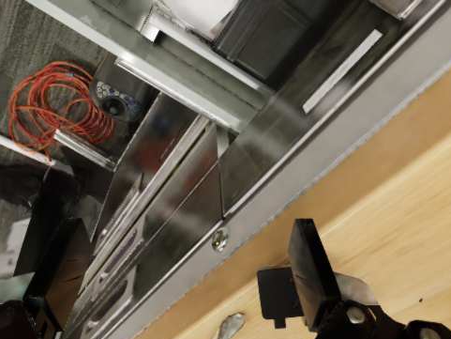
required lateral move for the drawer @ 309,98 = right
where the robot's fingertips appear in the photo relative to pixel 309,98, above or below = below
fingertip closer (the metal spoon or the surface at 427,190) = the surface at 427,190
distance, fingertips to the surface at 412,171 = 10.7 centimeters
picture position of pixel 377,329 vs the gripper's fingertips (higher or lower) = lower
